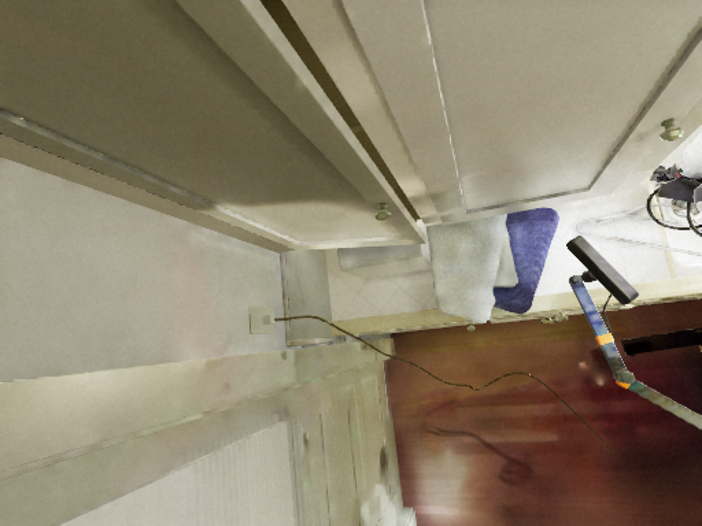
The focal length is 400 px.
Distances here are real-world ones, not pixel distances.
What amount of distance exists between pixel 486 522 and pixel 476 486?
6.61 inches

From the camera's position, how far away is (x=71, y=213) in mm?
609

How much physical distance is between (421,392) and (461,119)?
193.3 cm

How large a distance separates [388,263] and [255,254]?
0.396 m

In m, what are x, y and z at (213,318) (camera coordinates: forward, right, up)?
(0.878, -0.299, -0.121)

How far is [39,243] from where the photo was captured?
0.556m

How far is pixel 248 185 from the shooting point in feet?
2.179

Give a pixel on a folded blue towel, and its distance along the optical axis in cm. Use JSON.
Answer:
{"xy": [517, 299], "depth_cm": 121.3}

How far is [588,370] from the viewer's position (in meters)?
1.996

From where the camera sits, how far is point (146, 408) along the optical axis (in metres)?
0.656

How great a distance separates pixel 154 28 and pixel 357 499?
171.1 centimetres

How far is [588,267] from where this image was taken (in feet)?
2.922

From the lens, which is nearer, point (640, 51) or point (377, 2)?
point (377, 2)

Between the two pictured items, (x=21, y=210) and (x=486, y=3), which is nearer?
(x=486, y=3)

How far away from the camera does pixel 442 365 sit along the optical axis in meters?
2.227

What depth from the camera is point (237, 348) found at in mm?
944

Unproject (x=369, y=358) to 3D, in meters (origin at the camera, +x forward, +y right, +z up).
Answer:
(1.837, 0.084, -0.433)

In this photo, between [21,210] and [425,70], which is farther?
[21,210]
